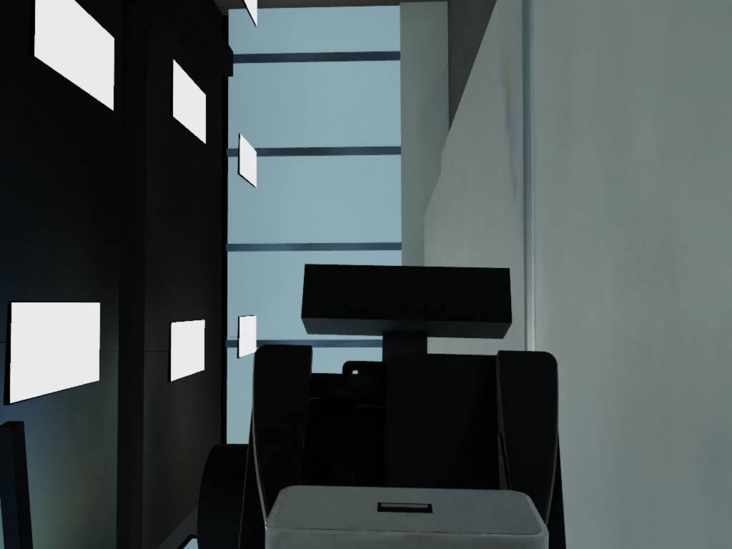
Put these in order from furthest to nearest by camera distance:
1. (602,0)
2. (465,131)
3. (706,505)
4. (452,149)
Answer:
(452,149) → (465,131) → (602,0) → (706,505)

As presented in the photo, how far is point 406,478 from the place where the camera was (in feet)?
0.80

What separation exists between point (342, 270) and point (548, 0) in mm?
576

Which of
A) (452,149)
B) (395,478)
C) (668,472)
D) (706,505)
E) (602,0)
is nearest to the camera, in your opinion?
(395,478)

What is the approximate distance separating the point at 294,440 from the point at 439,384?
6.0 cm

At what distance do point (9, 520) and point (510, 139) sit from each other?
1.41 m

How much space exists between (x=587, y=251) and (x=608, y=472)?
7.32 inches

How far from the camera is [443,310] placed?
29.6cm

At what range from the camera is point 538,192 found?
0.81m

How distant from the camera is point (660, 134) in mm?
441

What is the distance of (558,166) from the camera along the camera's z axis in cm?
71.0

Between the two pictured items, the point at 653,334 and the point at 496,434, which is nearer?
the point at 496,434

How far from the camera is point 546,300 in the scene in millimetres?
771

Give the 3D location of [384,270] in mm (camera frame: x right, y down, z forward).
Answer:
(8, -2, 303)

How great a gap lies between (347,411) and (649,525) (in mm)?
298

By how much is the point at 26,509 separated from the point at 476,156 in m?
1.30

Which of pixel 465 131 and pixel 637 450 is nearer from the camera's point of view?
pixel 637 450

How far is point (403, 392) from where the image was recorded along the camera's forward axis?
10.03 inches

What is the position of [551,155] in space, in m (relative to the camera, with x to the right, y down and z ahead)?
(0.200, -0.128, 0.742)

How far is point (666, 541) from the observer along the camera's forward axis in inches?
17.11

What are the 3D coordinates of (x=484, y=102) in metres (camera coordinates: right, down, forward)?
(0.204, -0.297, 1.190)

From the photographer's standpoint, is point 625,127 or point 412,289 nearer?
point 412,289

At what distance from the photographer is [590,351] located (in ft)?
1.96
